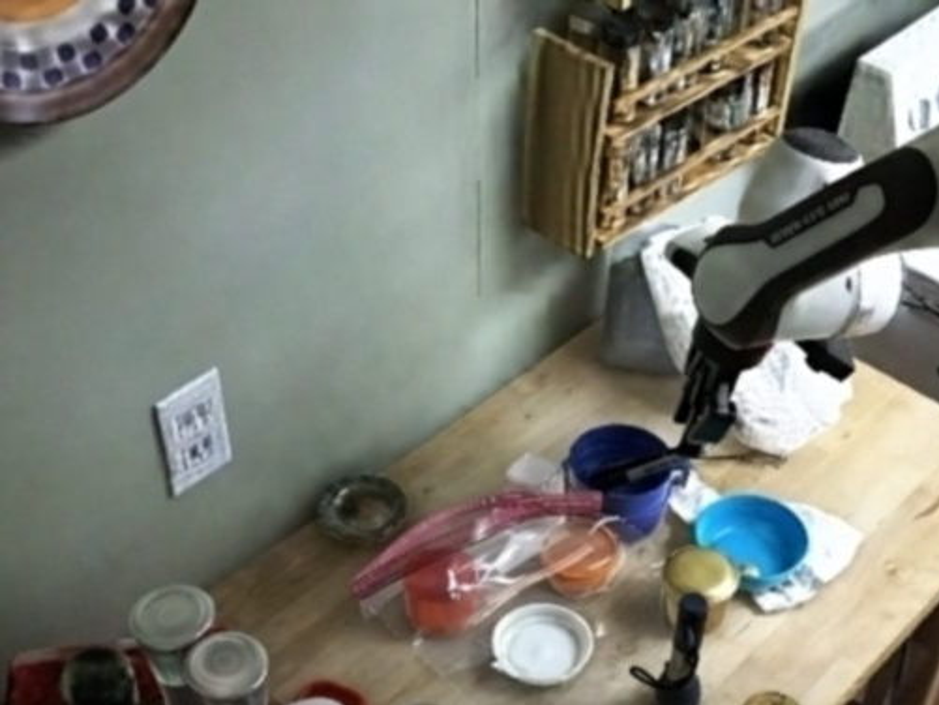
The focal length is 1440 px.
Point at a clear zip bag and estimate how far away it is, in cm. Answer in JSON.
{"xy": [516, 567], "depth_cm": 141.1}
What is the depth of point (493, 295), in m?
1.580
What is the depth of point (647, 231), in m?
1.668
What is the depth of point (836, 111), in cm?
206.9
